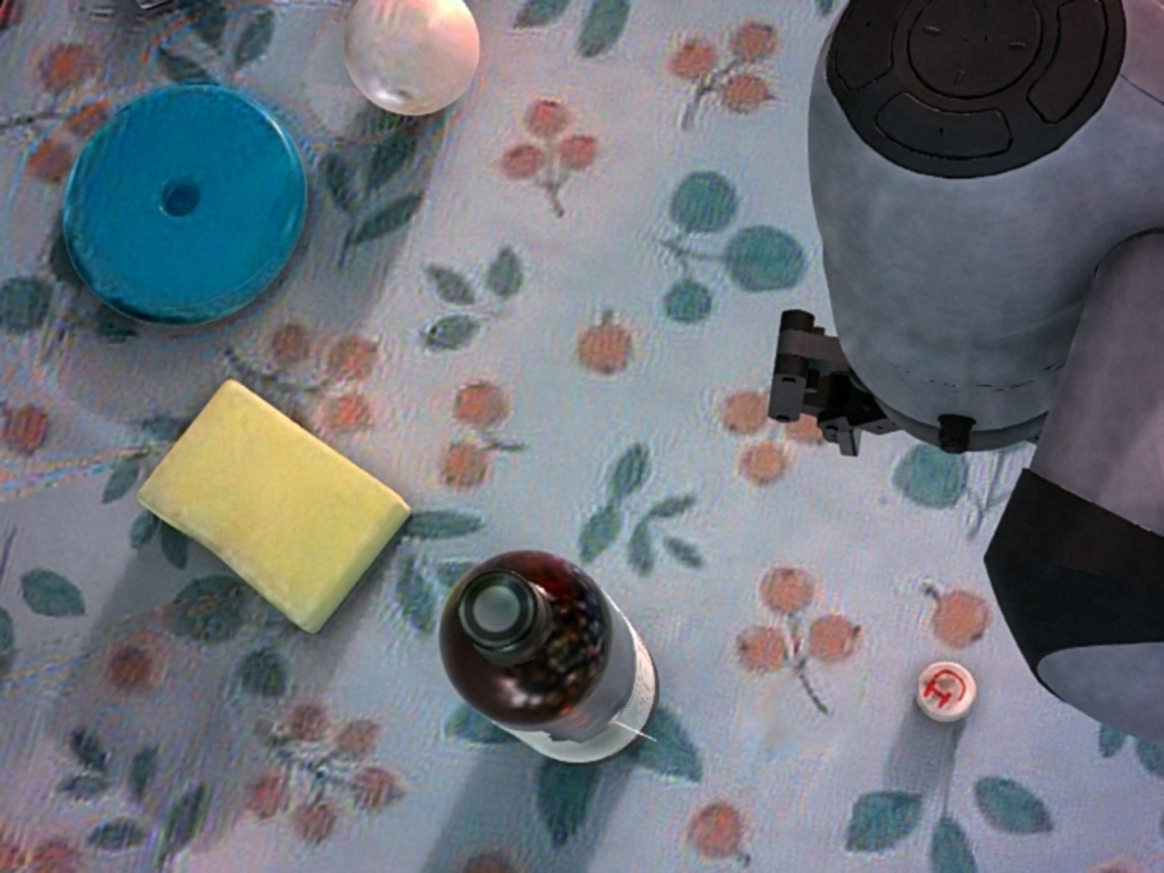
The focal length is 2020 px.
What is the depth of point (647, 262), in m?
0.913
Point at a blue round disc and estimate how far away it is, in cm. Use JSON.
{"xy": [165, 141], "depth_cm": 95.1}
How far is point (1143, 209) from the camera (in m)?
0.491
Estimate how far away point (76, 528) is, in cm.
92.2
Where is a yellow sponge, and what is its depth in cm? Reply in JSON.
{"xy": [281, 549], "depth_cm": 87.3}
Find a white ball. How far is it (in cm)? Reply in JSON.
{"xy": [414, 43], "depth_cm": 89.7}
